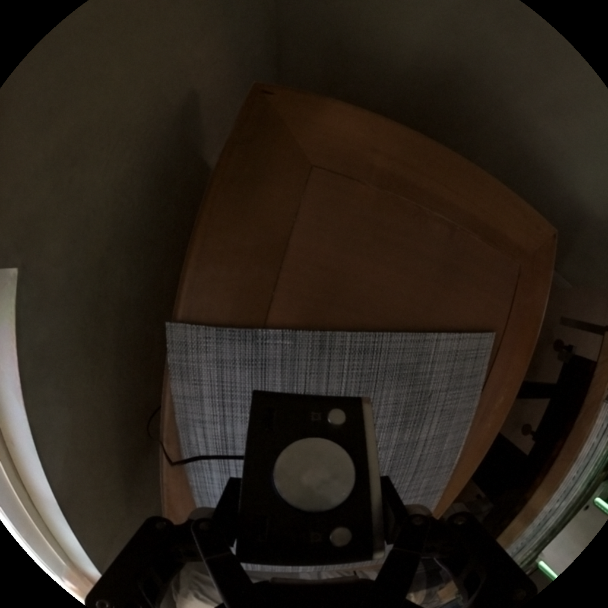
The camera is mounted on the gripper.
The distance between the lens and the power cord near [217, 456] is 15.2 centimetres.
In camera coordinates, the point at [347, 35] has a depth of 26.1 centimetres.
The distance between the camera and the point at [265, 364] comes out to 21.5 centimetres.
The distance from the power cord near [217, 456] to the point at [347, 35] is 59.0 centimetres.
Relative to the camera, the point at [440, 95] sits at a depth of 33.2 centimetres.
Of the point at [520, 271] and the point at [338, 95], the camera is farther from the point at [338, 95].
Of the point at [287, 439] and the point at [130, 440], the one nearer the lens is the point at [287, 439].
